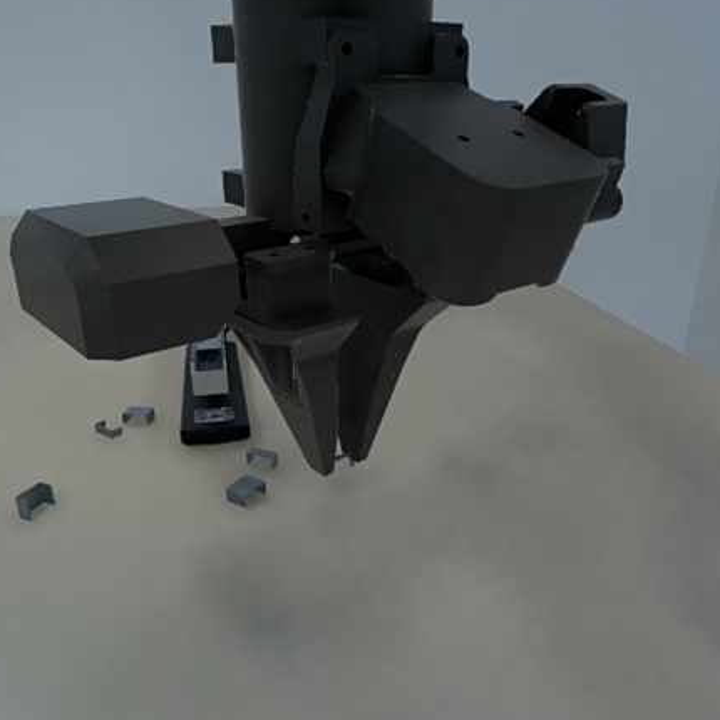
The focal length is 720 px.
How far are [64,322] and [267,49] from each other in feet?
0.29

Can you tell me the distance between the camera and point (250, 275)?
205 mm

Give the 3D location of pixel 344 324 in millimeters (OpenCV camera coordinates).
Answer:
(-5, -10, 212)

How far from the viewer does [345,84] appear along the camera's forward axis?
0.19m

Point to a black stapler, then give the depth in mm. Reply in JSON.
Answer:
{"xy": [205, 375], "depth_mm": 323}

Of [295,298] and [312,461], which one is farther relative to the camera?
[312,461]

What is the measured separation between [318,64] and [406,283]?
3.10 inches

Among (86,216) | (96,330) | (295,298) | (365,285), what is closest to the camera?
(96,330)

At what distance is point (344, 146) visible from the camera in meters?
0.18

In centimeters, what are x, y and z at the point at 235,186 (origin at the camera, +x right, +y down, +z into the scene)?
(-4.0, -5.4, 23.3)

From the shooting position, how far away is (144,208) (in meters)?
0.20

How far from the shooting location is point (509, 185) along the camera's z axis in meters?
0.16

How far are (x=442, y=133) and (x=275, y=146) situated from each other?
0.05 meters

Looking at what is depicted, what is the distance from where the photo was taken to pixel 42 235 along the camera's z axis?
18.0 centimetres

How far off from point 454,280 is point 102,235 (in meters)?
0.08

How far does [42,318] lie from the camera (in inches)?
7.50

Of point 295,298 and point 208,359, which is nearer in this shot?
point 295,298

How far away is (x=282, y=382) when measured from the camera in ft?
0.81
